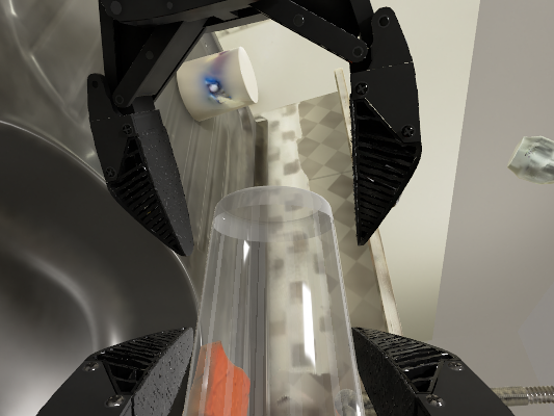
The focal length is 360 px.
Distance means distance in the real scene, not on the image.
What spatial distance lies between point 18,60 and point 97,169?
0.086 m

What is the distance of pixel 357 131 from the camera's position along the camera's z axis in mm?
144

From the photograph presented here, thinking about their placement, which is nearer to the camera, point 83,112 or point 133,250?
point 83,112

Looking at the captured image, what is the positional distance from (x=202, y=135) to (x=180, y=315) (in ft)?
0.797

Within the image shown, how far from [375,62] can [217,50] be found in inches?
20.92

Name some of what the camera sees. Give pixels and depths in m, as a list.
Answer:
- tap [541,150]: 0.307 m
- painted cup [205,78]: 0.437 m

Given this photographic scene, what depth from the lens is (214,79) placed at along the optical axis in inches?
17.14

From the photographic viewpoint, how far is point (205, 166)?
48.4 centimetres

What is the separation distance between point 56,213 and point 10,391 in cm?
14.7

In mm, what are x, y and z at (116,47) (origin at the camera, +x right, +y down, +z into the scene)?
(-72, -72, 157)

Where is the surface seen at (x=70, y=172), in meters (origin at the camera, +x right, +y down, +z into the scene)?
(-0.157, -0.027, 0.265)

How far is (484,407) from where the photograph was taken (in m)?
0.102

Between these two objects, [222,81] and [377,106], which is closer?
[377,106]

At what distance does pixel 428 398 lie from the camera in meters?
0.103

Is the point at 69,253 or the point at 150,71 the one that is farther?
the point at 69,253

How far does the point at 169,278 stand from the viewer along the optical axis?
38.2cm

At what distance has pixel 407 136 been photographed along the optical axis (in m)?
0.141

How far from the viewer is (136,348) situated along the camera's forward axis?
0.443 feet
